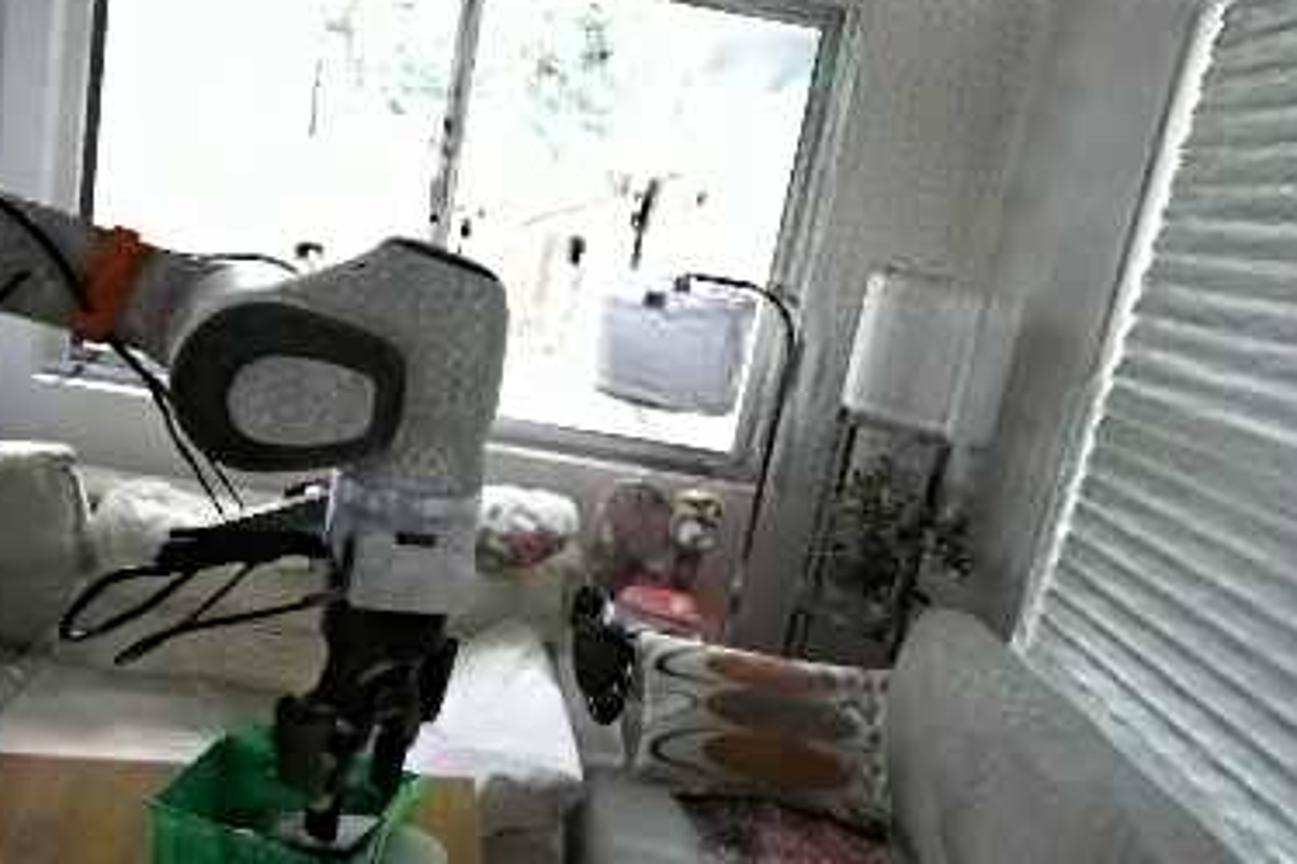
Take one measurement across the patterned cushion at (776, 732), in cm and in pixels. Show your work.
Actual span ≈ 43.2 cm
Opposite edges: (645, 710), (884, 750)
Span in pixels = √((884 − 645)² + (750 − 710)²) = 242 px
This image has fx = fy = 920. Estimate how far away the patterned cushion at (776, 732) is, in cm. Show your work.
Depth = focal length × actual span / span in pixels = 920 × 43.2 / 242 = 164.2 cm
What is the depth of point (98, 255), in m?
0.506
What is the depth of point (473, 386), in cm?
49.2
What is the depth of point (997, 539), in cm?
191.3
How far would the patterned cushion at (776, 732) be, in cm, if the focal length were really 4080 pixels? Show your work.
Depth = focal length × actual span / span in pixels = 4080 × 43.2 / 242 = 728.3 cm
